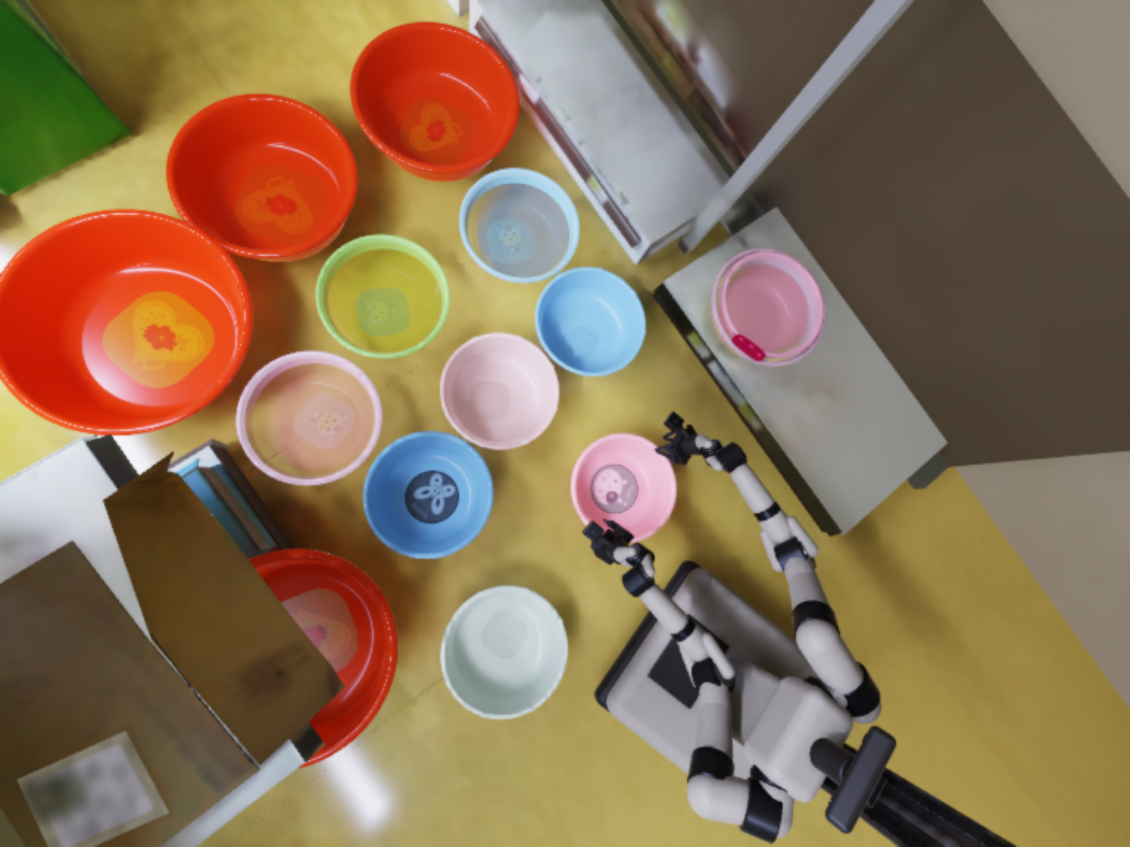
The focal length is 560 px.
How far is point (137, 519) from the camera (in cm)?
103.1
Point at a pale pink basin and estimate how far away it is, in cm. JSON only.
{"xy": [512, 381], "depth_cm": 177.5}
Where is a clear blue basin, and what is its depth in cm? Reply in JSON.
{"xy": [521, 219], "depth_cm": 186.3}
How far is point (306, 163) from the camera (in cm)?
176.1
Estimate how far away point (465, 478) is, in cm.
170.1
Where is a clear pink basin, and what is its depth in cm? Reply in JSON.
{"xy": [290, 415], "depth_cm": 163.9}
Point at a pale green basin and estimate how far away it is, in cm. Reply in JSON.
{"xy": [492, 675], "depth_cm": 163.1}
